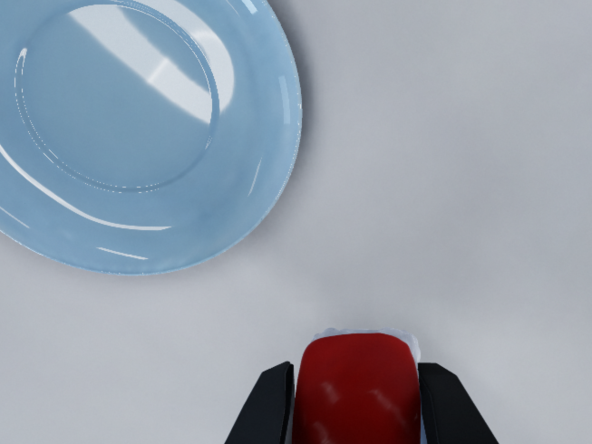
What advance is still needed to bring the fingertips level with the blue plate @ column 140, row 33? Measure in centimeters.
3.4
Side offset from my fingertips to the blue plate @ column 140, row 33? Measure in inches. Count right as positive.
-2.1
